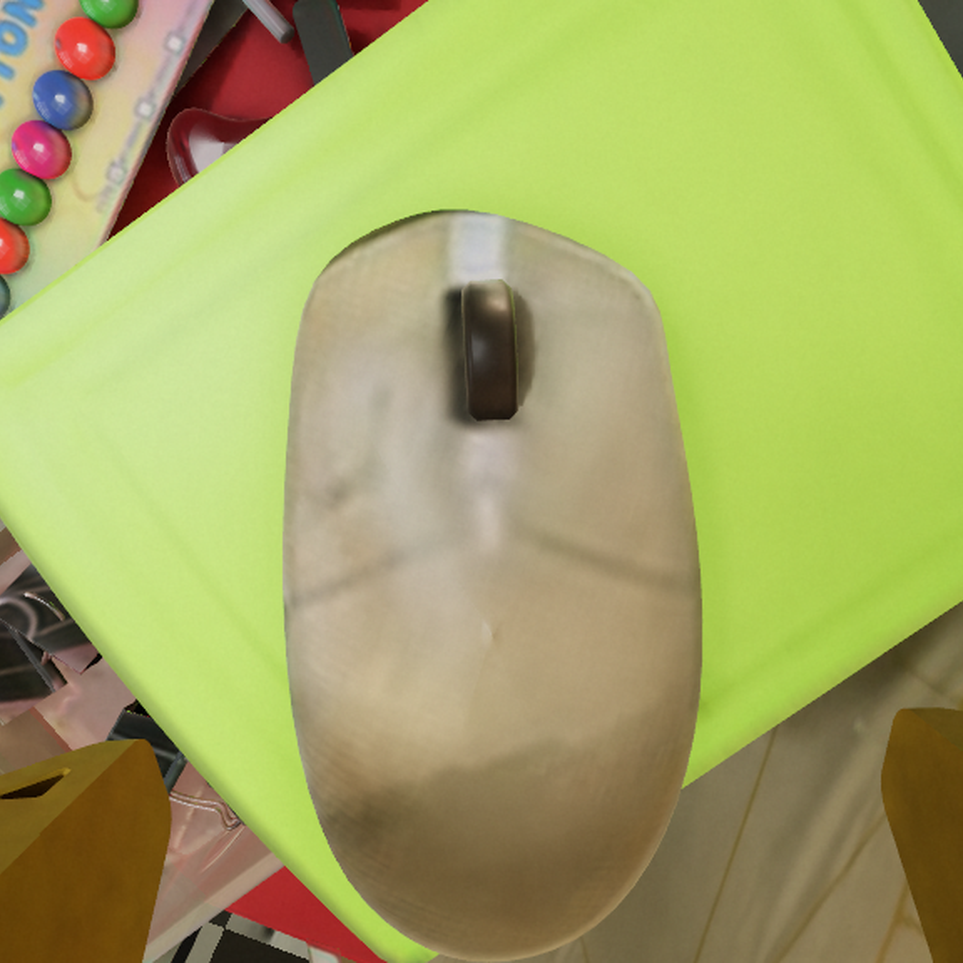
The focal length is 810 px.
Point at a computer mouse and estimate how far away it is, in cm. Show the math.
Position in the image: (418, 631)
Edges: (282, 585), (701, 585)
Span in pixels = 701 - 282 = 419 px
Physical span ≈ 6.0 cm
Depth = focal length · physical span / span in pixels = 810 · 6.0 / 419 = 11.6 cm
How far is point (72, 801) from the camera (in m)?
0.07
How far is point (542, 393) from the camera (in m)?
0.11
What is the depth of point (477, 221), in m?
0.12
